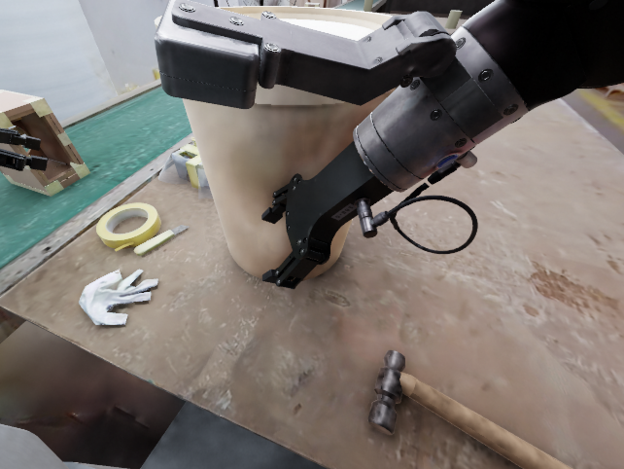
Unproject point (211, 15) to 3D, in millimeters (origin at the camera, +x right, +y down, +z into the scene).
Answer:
(-43, -92, 103)

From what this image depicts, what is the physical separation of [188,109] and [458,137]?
0.867ft

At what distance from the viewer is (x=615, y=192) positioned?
2.426ft

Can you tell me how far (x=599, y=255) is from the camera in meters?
0.567

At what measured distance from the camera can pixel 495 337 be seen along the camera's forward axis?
0.420m

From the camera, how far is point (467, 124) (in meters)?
0.137

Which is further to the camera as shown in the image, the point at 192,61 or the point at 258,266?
the point at 258,266

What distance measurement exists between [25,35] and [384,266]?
153.1cm

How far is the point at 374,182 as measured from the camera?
17.7cm

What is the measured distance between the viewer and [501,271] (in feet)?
1.680

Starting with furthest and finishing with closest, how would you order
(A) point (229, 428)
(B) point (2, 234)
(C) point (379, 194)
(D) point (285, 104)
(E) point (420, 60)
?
(A) point (229, 428) > (B) point (2, 234) > (D) point (285, 104) > (C) point (379, 194) > (E) point (420, 60)

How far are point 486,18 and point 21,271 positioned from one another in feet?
2.182

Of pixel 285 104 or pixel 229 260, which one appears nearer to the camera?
pixel 285 104

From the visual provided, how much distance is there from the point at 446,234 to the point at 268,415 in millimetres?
477

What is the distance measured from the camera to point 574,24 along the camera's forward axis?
0.113 meters

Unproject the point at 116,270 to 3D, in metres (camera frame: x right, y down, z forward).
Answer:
(-0.355, 0.063, 0.428)

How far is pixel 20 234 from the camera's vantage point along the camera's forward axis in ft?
1.494
